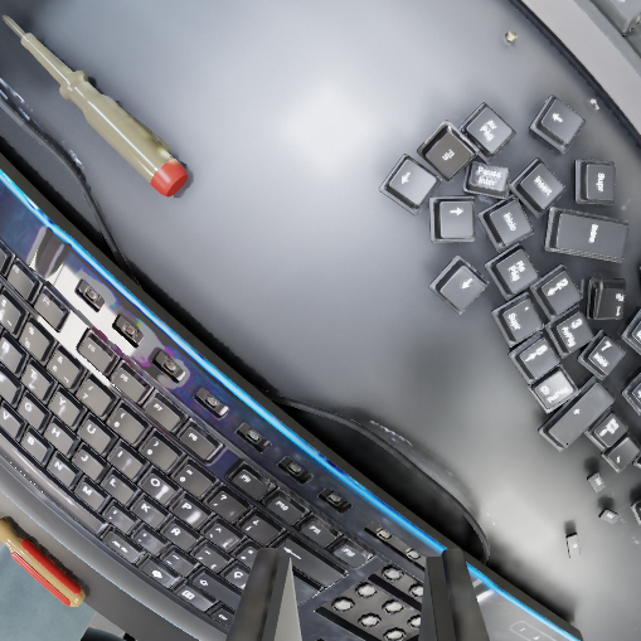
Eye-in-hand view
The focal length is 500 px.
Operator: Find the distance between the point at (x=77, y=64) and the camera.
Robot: 18.8 centimeters
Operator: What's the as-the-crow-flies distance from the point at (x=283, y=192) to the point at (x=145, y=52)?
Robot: 8.8 centimeters
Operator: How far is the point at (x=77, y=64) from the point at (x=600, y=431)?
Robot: 28.7 centimeters
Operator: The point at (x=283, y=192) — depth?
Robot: 19.5 centimeters
